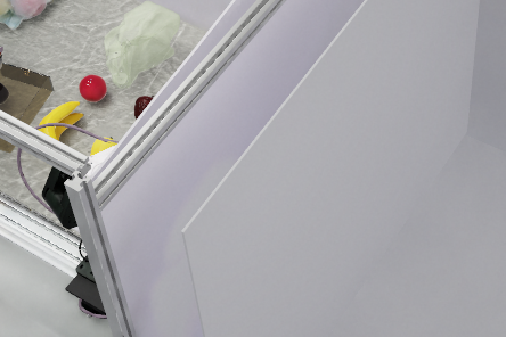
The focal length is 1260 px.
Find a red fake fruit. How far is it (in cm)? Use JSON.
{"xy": [90, 91], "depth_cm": 325.8}
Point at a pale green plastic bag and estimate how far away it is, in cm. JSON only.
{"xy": [151, 29], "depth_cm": 327.3}
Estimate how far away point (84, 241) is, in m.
2.003
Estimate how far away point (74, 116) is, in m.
3.244
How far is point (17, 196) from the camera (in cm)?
313.6
